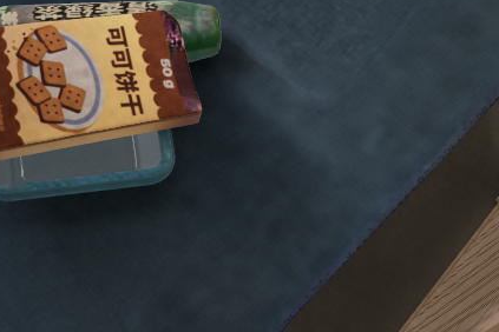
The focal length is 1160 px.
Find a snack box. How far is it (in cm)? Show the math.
Location: (14, 111)
Edge pixels: (71, 20), (94, 142)
Span in pixels = sqrt((94 - 71)^2 + (142 - 20)^2) = 124 px
Physical span: about 9.3 cm
Depth = focal length * physical span / span in pixels = 1160 * 9.3 / 124 = 87.0 cm
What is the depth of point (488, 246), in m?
1.402
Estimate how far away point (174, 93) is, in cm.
83.5
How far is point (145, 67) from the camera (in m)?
0.844
